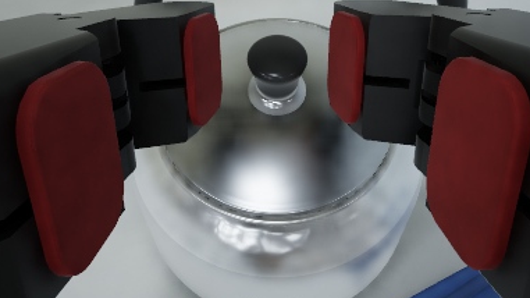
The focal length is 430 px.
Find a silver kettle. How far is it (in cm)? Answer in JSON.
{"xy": [198, 234], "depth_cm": 18.1}
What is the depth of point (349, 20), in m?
0.128
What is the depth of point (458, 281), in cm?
24.4
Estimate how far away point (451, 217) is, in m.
0.079
